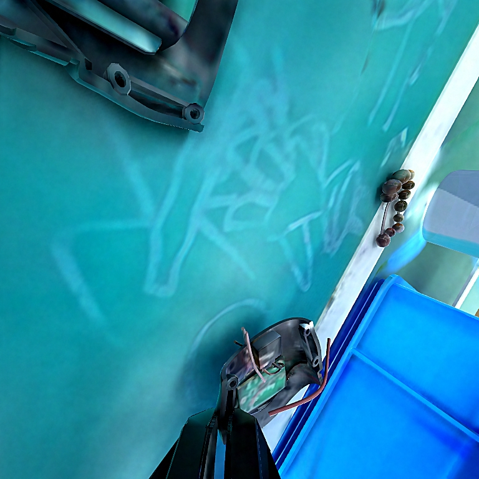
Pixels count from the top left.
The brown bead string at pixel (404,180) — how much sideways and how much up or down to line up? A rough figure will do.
10 cm right and 11 cm up, roughly.
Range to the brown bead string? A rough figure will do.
Estimated at 14 cm.
